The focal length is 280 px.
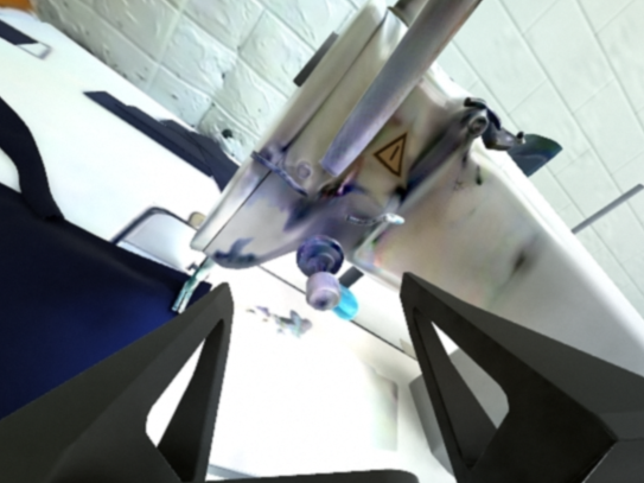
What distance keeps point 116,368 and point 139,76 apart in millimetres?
506

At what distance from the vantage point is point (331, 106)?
11.2 centimetres

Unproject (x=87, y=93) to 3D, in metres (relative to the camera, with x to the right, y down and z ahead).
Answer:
(-0.268, -0.170, 0.302)

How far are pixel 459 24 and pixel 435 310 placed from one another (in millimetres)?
81

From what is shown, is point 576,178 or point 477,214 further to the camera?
point 576,178

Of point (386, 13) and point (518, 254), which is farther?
point (518, 254)

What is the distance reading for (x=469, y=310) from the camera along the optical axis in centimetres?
8.0

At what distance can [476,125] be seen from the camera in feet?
0.347

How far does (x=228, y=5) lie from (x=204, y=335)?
0.463m

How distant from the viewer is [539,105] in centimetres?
47.3

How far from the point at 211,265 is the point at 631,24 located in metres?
0.673

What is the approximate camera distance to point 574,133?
503 mm

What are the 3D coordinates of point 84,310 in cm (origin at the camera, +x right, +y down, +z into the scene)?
(-13.5, 3.9, 15.3)

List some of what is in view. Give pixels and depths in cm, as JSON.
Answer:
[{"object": "sewing machine tension knob", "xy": [324, 291], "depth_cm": 11.1}, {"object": "white sewing machine", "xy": [367, 170], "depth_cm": 11.6}]

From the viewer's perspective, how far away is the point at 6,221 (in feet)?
0.496

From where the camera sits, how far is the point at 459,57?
0.427 metres

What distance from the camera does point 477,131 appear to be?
107mm

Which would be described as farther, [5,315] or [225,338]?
[5,315]
